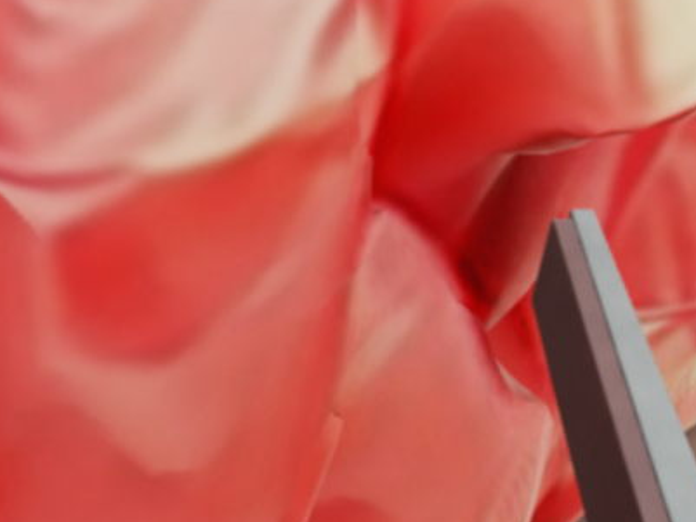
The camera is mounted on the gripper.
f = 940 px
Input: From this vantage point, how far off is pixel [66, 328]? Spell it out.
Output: One hundred seventy-four millimetres.
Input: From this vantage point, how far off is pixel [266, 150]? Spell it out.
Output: One hundred seventy-nine millimetres.
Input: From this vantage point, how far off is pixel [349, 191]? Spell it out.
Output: One hundred ninety-four millimetres.
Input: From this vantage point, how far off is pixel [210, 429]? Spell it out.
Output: One hundred ninety-seven millimetres.
